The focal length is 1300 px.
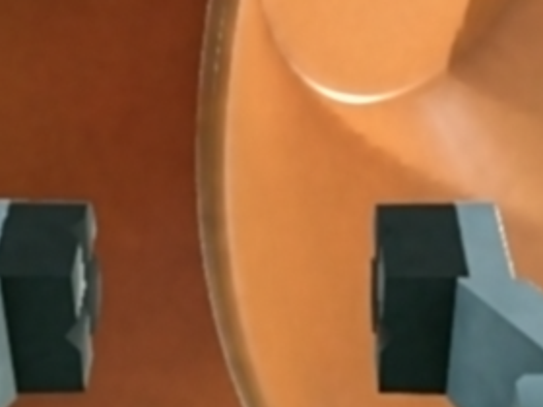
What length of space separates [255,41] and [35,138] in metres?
0.040

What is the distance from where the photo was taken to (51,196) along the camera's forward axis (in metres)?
0.220

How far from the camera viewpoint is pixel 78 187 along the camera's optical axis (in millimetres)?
223

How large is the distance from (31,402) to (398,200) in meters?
0.081

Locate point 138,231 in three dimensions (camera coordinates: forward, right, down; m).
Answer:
(0.239, -0.024, 0.005)

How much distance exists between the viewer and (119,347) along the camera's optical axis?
24.7 centimetres

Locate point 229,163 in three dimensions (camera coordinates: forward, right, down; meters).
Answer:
(0.176, -0.006, -0.005)

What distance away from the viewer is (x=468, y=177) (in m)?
0.272

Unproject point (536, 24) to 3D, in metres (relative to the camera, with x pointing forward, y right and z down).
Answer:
(0.282, 0.058, -0.039)

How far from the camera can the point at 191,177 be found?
242 millimetres

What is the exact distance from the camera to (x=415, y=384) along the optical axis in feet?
0.501

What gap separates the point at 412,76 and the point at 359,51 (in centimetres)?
2.0

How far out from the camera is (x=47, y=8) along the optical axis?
7.95 inches

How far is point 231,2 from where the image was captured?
14.9 centimetres

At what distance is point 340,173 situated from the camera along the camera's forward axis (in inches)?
9.74
